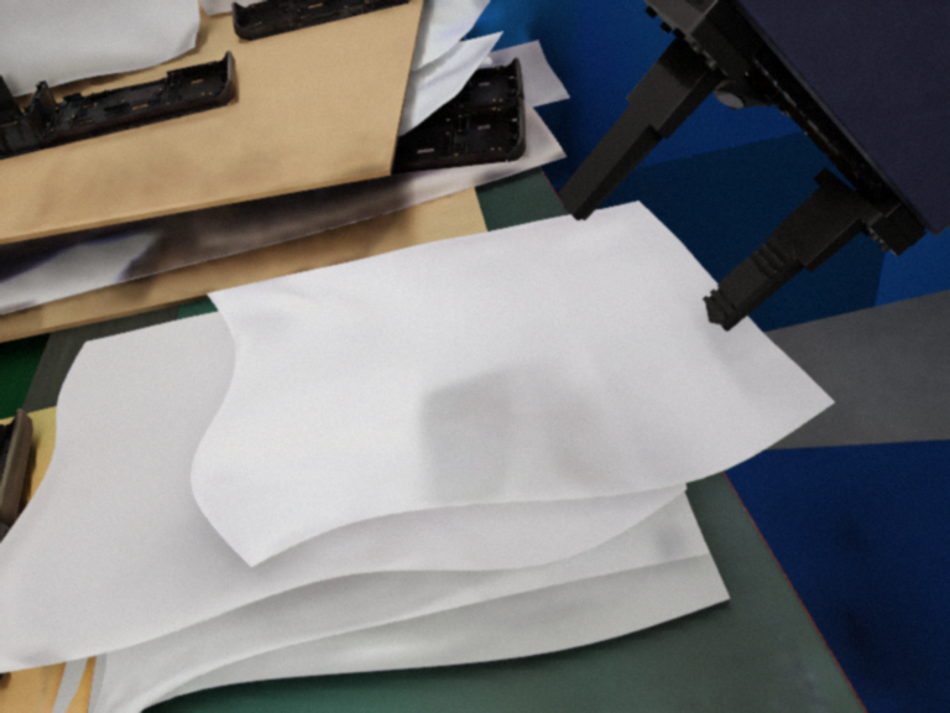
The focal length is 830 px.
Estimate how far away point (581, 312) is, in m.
0.38
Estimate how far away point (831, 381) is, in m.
1.29
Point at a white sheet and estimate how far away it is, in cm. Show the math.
Location: (314, 400)
Edge pixels: (205, 433), (754, 323)
Span in the image = √((754 − 205)² + (433 − 323)²) = 560 px
True span ≈ 24.3 cm
Distance = focal length × true span ÷ span in the image = 830 × 24.3 ÷ 560 = 36.0 cm
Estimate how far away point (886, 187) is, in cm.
29.6
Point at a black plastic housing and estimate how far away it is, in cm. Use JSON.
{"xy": [176, 90], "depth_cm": 61.4}
